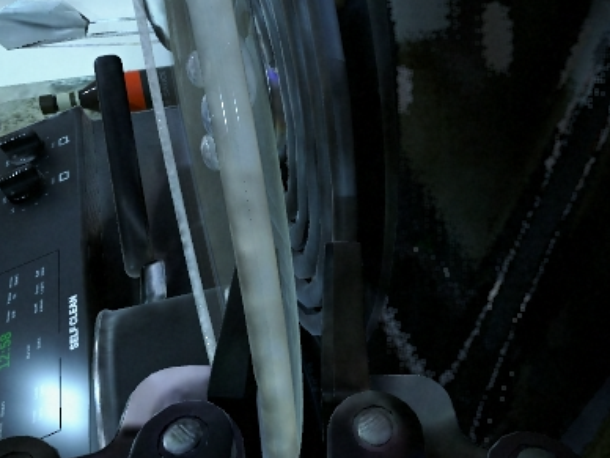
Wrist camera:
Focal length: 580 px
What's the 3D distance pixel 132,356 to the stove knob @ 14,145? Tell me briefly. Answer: Estimated: 580 millimeters.
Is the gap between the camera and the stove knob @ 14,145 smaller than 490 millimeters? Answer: no
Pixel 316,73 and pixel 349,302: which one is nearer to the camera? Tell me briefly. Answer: Looks like pixel 349,302.
